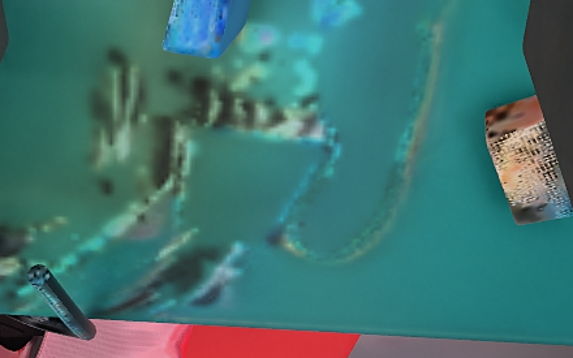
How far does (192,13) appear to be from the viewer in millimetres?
231

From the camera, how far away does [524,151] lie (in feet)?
0.864

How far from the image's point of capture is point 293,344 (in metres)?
0.716

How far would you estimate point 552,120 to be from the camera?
8.0cm

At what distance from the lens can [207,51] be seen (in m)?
0.236

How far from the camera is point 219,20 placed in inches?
9.15

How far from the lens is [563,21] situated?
0.254 feet

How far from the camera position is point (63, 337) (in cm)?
57.0
